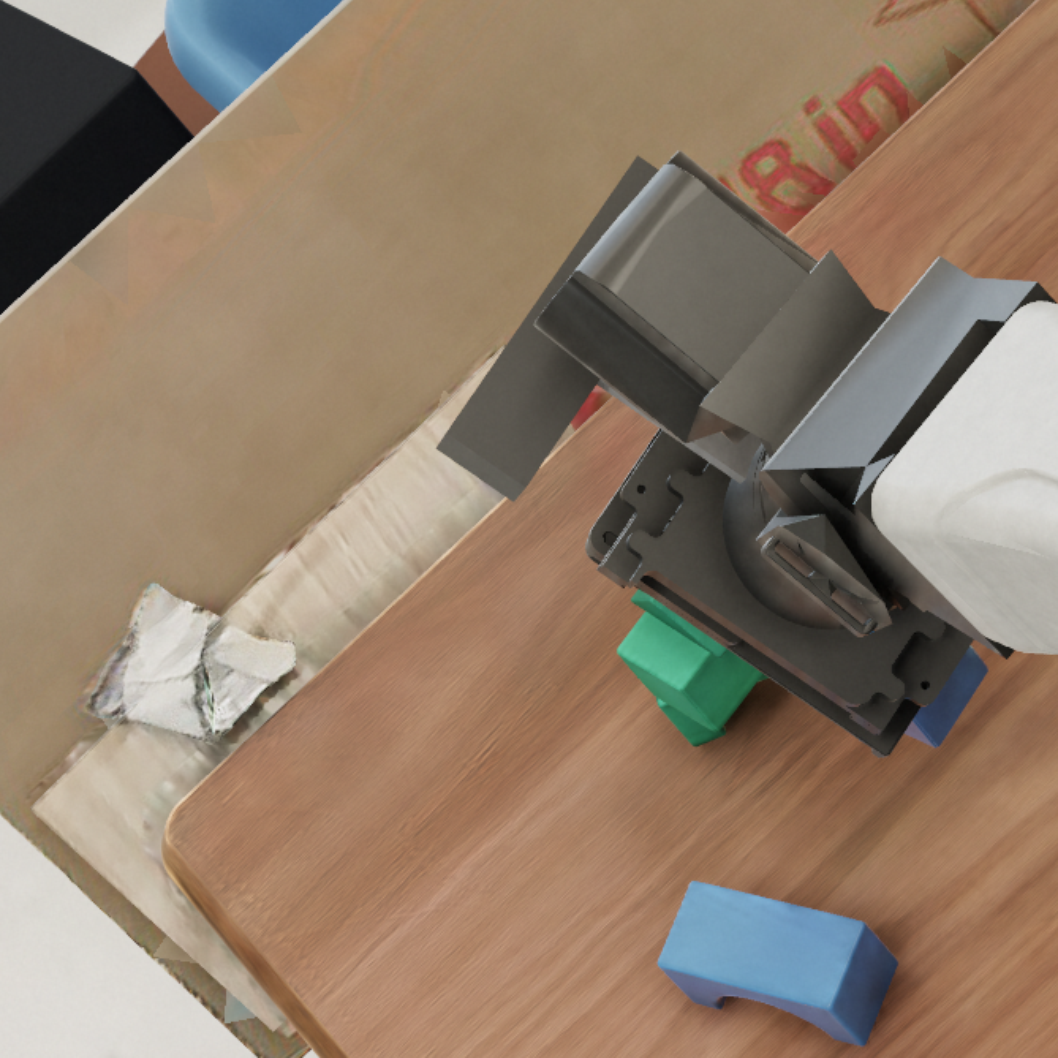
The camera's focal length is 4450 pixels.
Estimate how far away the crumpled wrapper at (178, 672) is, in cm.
153.6
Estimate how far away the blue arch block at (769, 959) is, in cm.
130.5
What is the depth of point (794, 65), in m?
1.466
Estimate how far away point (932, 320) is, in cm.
102.7
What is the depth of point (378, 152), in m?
1.407
